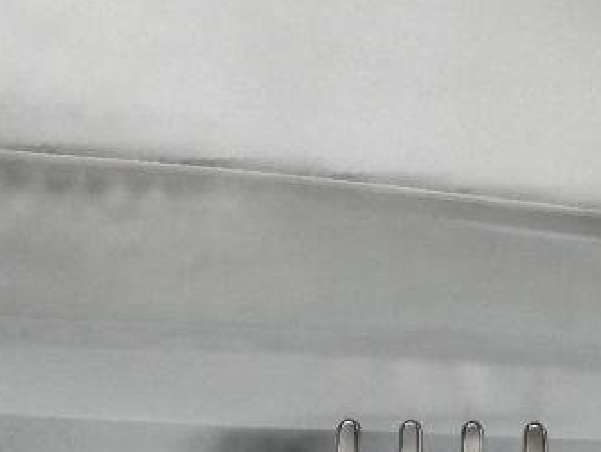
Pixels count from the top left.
Q: Distance to the spot at pixel (310, 400) exceeds distance to the spot at pixel (272, 209) by how much?
A: 3.4 cm
Q: depth from camera for the spot at pixel (243, 290)
A: 8.8 cm
Q: please estimate depth for the spot at pixel (116, 368)
A: 10.1 cm
